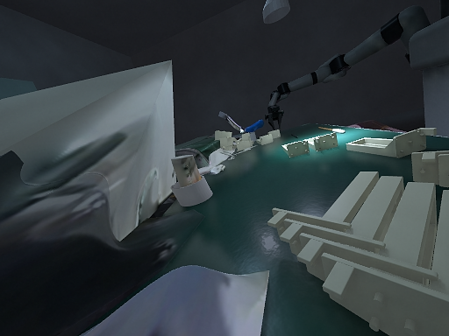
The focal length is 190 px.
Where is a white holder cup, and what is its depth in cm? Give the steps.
Pixel: (197, 192)
Edges: (177, 198), (206, 183)
Size in pixels = sqrt((206 - 177)**2 + (198 - 183)**2) = 33 px
Actual size ~ 7.7 cm
Distance from the camera = focal length * actual size / size in pixels = 190 * 7.7 / 33 = 44.3 cm
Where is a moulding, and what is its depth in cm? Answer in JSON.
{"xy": [405, 251], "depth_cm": 11.5}
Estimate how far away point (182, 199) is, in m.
0.427
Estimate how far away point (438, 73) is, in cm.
63.4
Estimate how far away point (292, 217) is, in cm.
18.5
